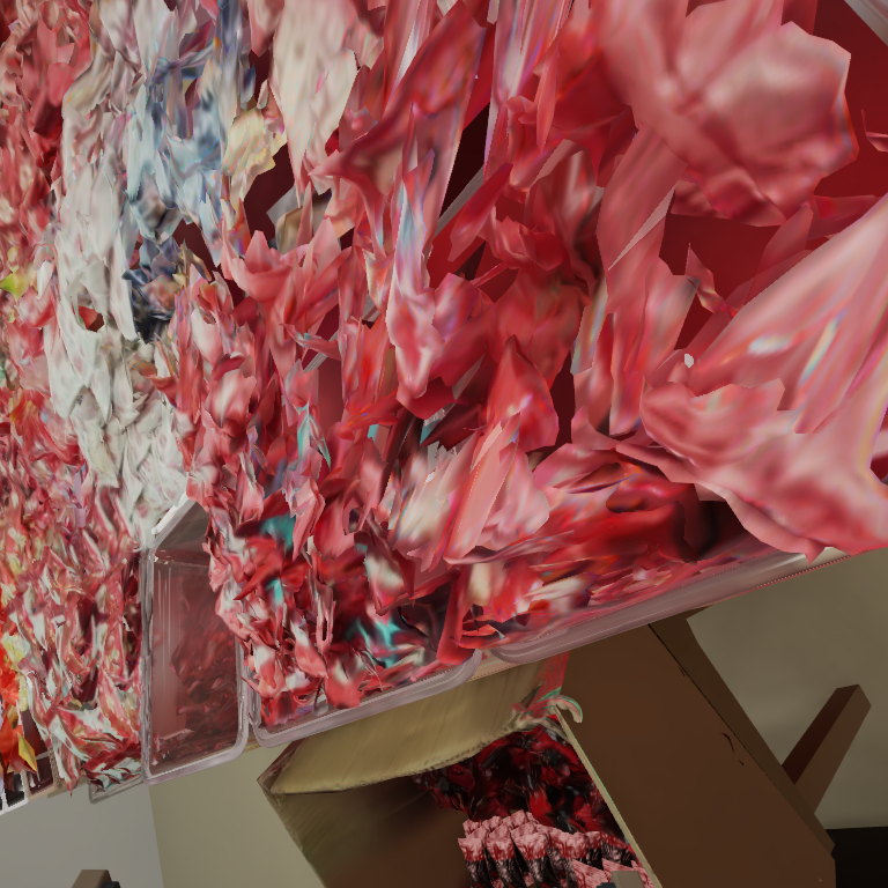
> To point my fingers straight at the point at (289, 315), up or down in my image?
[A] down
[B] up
B
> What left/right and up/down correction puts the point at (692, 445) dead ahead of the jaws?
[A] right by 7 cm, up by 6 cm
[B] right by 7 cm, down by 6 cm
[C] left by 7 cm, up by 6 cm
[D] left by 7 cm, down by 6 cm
A
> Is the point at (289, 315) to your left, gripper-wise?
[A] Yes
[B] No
A
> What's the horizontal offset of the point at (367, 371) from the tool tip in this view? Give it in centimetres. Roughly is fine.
Left by 1 cm
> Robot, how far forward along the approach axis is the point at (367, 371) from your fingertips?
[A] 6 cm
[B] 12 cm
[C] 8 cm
B
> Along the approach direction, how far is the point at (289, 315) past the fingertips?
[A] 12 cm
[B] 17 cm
B
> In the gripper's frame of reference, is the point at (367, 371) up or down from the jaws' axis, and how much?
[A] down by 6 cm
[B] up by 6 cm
B
